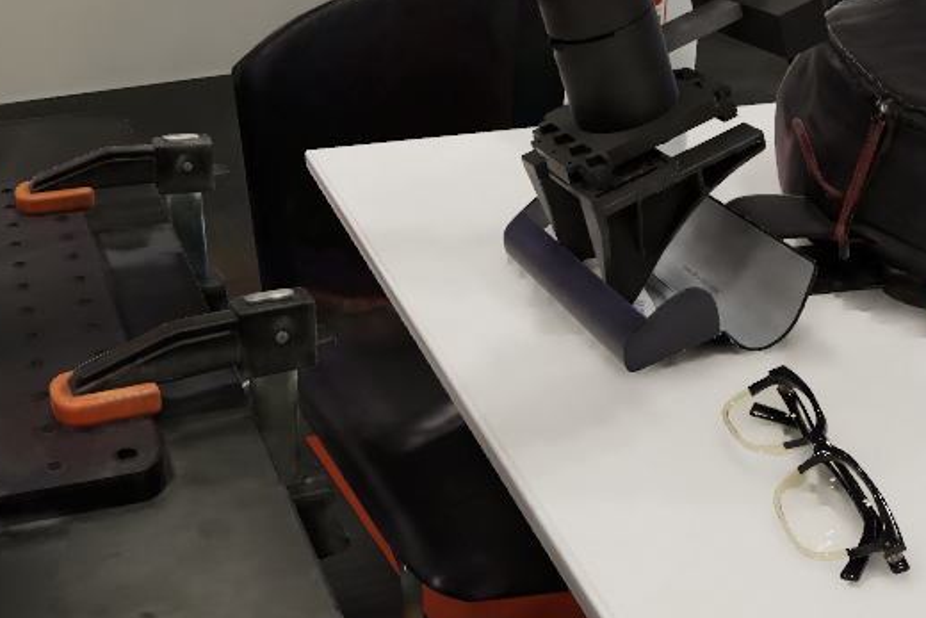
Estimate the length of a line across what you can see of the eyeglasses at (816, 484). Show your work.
Physical size: about 4.0 cm
Endpoints: (776, 511), (854, 460)
Apparent size = sqrt((854 - 776)^2 + (511 - 460)^2) = 93 px
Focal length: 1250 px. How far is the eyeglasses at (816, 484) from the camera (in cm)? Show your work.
Distance from the camera = focal length * physical size / apparent size = 1250 * 4.0 / 93 = 53.8 cm
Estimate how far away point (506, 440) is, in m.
0.615
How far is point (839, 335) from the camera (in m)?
0.699
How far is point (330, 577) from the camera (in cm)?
165.4
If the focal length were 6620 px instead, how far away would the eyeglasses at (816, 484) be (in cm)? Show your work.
Distance from the camera = focal length * physical size / apparent size = 6620 * 4.0 / 93 = 284.7 cm
